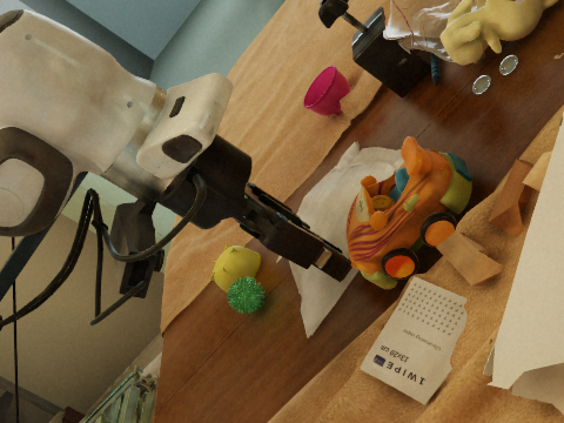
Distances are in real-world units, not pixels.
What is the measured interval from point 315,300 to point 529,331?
0.375 metres

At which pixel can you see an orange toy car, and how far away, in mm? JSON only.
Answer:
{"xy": [440, 182], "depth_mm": 709}

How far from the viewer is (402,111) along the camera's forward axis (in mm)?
941

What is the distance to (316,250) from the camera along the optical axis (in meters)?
0.766

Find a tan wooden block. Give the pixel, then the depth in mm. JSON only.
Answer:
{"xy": [454, 246], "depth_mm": 660}

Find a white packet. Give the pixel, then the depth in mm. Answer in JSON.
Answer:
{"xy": [422, 357], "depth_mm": 635}

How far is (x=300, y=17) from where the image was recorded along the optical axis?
1454 millimetres

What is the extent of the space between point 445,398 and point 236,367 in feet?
1.317

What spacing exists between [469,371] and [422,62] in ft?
1.454

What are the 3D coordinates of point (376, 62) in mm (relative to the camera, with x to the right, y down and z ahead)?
(97, -152, 930)

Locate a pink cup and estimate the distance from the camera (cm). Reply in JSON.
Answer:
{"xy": [333, 88], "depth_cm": 105.1}

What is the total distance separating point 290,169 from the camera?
3.583 feet

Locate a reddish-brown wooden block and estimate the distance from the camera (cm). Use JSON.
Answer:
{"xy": [508, 213], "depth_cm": 64.3}

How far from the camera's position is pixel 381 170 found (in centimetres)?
88.9

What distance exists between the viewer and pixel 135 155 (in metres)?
0.712

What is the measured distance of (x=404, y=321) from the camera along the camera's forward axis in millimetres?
658

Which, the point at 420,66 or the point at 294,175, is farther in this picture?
the point at 294,175

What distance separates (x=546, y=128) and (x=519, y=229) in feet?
0.295

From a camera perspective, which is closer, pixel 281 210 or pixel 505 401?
pixel 505 401

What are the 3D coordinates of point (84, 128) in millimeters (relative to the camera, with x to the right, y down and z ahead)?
(-151, -63, 700)

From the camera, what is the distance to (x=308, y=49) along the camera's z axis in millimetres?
1315

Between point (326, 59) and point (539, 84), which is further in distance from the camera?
point (326, 59)
